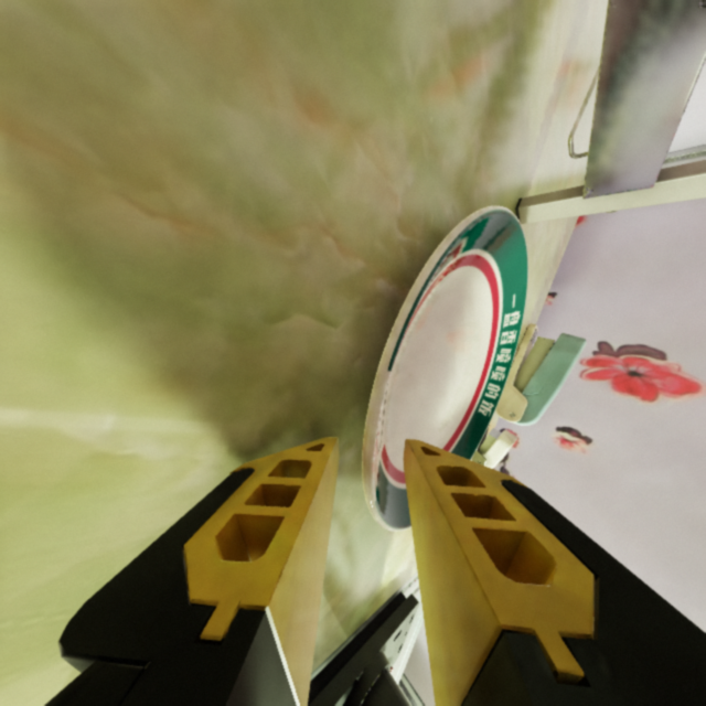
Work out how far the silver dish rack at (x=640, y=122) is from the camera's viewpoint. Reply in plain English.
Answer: It's roughly 10.8 centimetres from the lens.
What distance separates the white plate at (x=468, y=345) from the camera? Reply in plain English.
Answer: Its depth is about 17.4 centimetres.
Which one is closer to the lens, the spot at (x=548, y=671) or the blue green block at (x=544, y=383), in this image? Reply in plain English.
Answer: Going with the spot at (x=548, y=671).
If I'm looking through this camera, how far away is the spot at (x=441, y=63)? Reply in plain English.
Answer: Its depth is about 9.0 centimetres.
